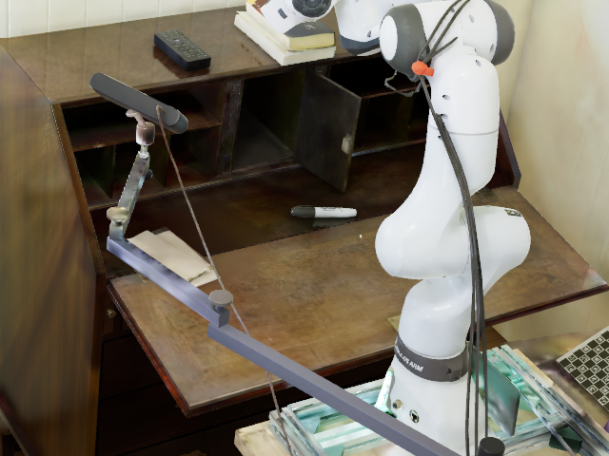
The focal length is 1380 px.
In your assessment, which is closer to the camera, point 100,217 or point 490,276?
point 490,276

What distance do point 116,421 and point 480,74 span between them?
3.645 feet

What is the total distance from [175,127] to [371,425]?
23.86 inches

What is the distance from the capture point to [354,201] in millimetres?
2867

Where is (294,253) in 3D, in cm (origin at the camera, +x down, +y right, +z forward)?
(4.9, -1.9, 269.2)

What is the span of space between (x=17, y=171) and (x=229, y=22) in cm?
54.9

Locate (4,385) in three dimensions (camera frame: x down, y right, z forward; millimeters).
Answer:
(357, -681, 3131)

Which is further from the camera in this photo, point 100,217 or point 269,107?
point 269,107

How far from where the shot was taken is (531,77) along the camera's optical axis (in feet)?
11.760

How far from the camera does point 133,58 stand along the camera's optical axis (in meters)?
2.727

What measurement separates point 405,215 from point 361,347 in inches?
17.92

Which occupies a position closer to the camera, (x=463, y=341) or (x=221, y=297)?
(x=221, y=297)

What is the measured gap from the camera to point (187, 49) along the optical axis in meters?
2.732

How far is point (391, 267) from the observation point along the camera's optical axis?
2.150 meters

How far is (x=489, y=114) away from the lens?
6.857 ft

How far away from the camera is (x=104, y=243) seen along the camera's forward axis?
262.7 cm

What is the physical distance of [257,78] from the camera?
3.059 m
